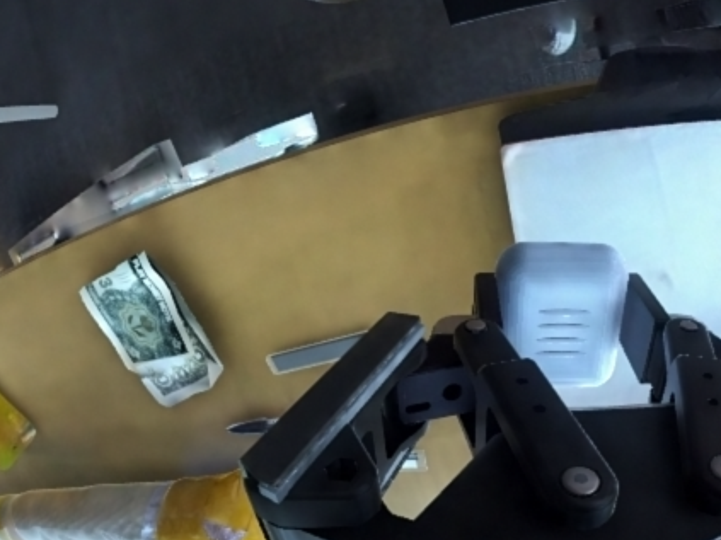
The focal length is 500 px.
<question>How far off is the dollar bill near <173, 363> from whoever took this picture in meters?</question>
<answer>0.280 m</answer>
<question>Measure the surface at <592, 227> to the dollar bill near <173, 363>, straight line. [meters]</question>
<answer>0.235 m</answer>
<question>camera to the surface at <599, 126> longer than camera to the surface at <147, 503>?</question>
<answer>no</answer>
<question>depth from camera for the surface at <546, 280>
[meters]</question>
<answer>0.141 m</answer>
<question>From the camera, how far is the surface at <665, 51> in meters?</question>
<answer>0.142 m</answer>
